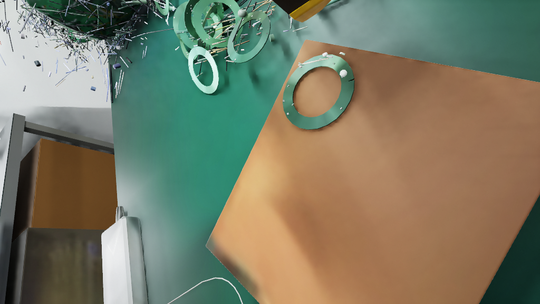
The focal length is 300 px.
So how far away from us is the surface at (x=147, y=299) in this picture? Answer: 419 millimetres
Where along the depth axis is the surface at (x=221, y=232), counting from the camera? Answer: 282 millimetres
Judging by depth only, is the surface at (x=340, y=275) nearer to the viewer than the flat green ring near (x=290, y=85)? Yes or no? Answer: Yes
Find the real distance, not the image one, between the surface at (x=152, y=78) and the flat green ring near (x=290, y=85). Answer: 385 millimetres
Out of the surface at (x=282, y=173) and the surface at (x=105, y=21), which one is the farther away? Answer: The surface at (x=105, y=21)
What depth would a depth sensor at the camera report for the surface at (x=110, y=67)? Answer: 679 millimetres
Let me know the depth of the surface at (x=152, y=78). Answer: 562 millimetres
